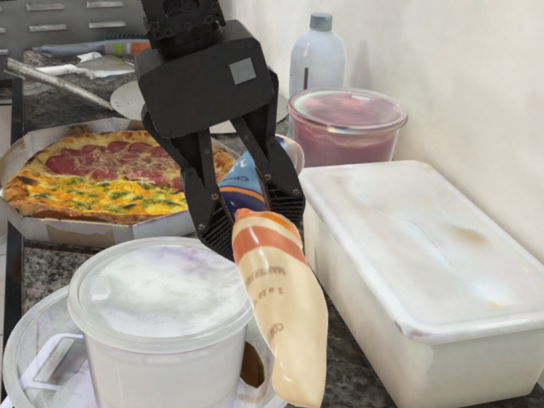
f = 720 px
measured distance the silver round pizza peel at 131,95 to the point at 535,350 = 954 mm
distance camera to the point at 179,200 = 1001 mm
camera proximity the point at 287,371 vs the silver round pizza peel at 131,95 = the point at 287,371
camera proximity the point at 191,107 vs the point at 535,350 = the point at 191,107
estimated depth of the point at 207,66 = 443 mm
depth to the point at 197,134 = 485 mm
